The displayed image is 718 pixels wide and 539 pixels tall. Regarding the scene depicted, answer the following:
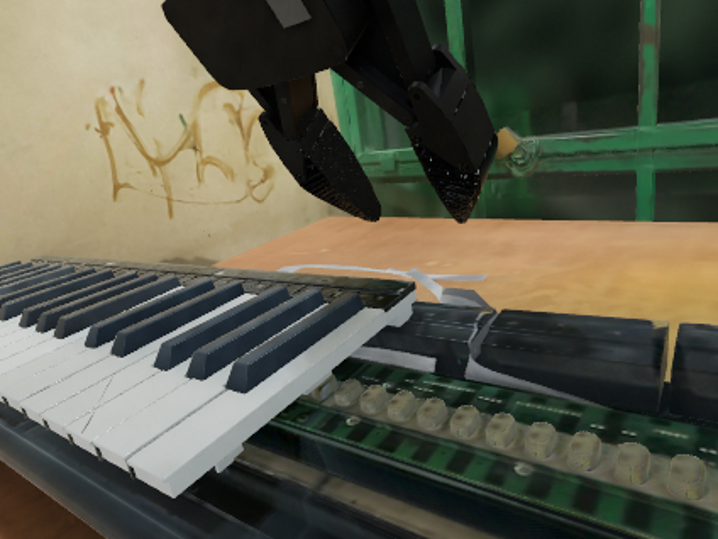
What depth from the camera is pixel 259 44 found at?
7.79 inches

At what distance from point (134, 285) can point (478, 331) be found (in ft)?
0.832

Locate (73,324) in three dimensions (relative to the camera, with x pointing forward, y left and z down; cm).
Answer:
(30.3, 18.2, 3.5)

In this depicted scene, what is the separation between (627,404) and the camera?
222 mm

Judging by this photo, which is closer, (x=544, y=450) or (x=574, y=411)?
(x=544, y=450)

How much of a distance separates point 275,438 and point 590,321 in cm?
16.0

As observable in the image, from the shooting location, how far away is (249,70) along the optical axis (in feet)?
0.697

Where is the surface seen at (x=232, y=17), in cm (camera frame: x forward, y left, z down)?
(19.1, 4.9, -9.6)

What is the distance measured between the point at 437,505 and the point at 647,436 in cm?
7.6

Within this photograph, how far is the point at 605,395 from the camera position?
227 mm

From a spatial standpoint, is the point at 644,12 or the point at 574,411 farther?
the point at 644,12

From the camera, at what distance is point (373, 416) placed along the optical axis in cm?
21.0

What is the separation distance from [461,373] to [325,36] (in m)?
0.174

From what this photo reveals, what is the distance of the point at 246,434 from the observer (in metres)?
0.187

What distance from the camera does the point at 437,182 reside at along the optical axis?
0.814ft

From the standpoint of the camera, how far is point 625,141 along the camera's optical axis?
616 mm

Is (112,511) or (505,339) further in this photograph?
(505,339)
